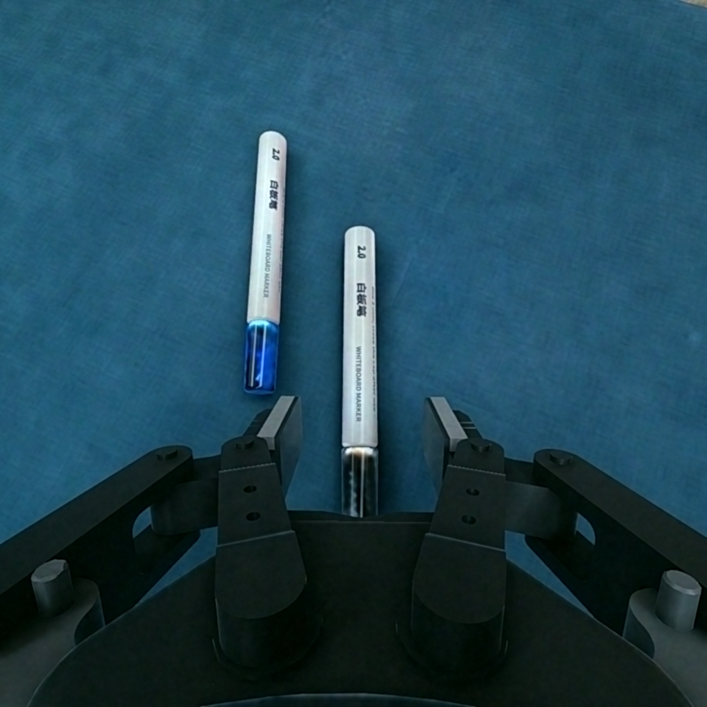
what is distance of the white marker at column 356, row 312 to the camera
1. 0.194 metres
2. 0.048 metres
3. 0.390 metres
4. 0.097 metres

1. 0.194 metres

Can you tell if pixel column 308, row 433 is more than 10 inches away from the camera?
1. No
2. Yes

1. No

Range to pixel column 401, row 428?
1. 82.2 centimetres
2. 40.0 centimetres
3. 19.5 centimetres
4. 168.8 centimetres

3. 19.5 centimetres

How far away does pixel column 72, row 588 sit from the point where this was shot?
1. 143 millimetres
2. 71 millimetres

2. 71 millimetres

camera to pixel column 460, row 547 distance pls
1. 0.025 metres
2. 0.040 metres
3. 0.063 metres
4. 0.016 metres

3. 0.063 metres

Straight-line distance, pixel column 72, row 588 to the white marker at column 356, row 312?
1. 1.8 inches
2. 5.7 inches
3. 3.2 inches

2. 5.7 inches

